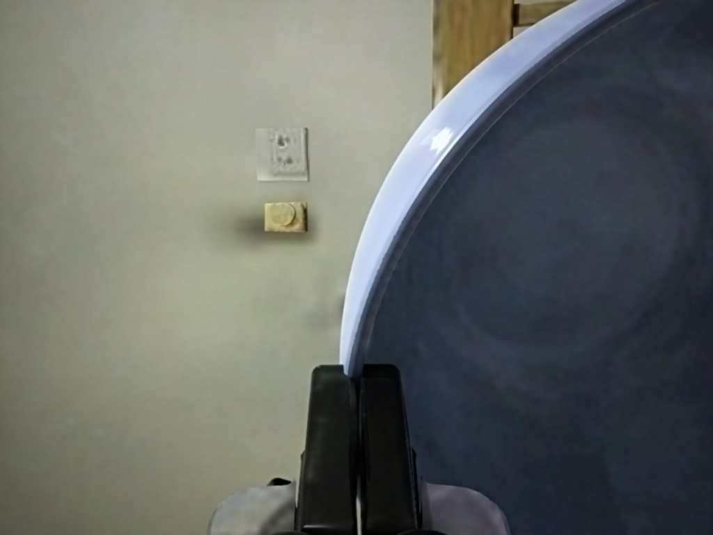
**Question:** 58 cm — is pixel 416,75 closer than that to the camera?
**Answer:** No

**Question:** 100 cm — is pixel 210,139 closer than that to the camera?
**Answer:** No

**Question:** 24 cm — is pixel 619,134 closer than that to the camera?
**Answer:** Yes

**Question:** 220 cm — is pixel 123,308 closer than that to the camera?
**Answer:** Yes

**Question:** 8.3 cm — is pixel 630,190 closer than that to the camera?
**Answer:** No

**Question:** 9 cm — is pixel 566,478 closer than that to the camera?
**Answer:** No

